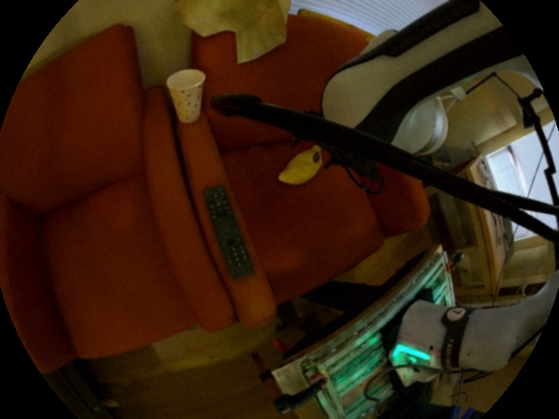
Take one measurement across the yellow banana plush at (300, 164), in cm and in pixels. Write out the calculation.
Physical size ≈ 9.0 cm
Opposite edges: (293, 158), (312, 176)
Apparent size = √((312 − 293)² + (176 − 158)²) = 26 px
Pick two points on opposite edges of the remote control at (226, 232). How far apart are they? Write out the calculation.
Physical size ≈ 4.5 cm
Opposite edges: (215, 236), (239, 228)
Apparent size = √((239 − 215)² + (236 − 228)²) = 25 px
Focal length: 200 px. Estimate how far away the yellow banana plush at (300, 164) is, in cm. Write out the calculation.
Depth = focal length × physical size ÷ apparent size = 200 × 9.0 ÷ 26 = 69.2 cm
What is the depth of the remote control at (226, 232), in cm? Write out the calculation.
Depth = focal length × physical size ÷ apparent size = 200 × 4.5 ÷ 25 = 36.0 cm
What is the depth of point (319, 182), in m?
0.699
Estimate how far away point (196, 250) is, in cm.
32.6
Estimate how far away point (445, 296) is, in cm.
42.6
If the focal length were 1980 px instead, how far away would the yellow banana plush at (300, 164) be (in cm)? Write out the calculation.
Depth = focal length × physical size ÷ apparent size = 1980 × 9.0 ÷ 26 = 685.4 cm
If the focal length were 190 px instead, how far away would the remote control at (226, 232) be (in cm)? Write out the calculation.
Depth = focal length × physical size ÷ apparent size = 190 × 4.5 ÷ 25 = 34.2 cm
